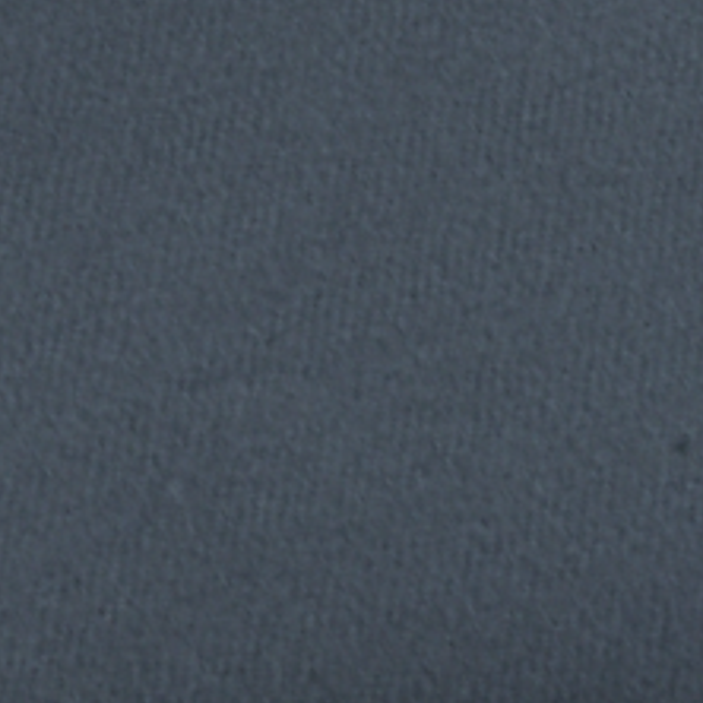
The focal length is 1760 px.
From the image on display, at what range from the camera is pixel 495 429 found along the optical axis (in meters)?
0.161

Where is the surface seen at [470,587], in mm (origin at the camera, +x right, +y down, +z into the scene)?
(11, 21, 159)

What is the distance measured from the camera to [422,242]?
0.165 meters

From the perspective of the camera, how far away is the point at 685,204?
0.165m

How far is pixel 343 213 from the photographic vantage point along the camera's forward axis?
0.544 feet

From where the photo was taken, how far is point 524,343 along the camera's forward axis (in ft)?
0.534

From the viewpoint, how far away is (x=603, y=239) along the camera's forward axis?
164 mm

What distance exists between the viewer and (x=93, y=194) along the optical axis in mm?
167

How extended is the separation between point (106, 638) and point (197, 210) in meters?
0.040

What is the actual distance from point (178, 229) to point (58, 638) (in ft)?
0.127

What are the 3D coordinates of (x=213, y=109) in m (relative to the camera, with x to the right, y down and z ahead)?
(-0.013, -0.023, 0.168)

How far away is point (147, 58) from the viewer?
0.556 feet

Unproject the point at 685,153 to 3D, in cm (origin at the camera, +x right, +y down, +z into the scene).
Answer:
(3.2, -1.9, 16.6)

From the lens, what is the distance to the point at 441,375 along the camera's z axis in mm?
162
